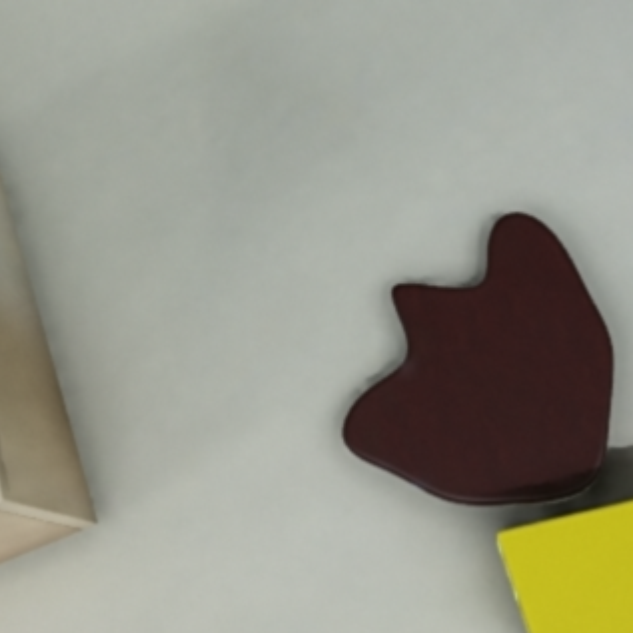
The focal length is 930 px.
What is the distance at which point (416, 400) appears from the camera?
268 millimetres

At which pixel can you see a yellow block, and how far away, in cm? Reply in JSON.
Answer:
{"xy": [562, 562], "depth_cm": 23.1}

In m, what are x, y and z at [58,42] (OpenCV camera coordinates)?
(-0.098, -0.104, 0.336)

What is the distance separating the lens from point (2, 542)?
25.8 cm

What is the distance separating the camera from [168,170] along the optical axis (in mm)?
312

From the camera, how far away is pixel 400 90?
0.306 meters

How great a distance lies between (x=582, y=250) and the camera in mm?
282

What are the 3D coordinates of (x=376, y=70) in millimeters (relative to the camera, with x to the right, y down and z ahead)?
(19, -81, 310)

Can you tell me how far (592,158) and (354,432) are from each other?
10.7 centimetres

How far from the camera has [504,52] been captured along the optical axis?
30.4 cm

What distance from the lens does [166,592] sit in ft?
0.893

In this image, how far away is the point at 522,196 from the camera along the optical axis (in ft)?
0.948

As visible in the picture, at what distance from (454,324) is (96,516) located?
0.393 ft
